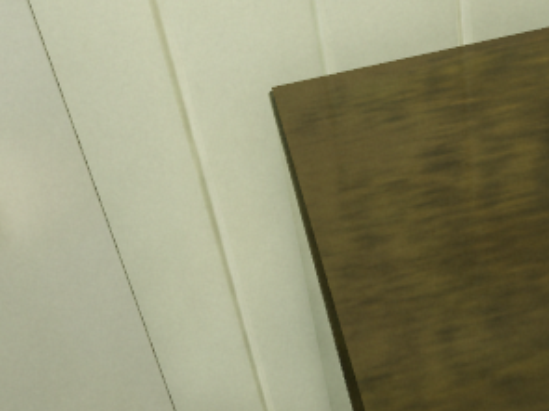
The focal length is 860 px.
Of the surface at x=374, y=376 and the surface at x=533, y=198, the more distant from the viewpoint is the surface at x=533, y=198.
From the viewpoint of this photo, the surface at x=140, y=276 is 55.9 cm away.
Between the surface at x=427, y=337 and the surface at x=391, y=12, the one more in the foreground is the surface at x=427, y=337.
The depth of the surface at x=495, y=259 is 33.1 cm.
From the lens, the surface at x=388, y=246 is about 34.8 cm away.
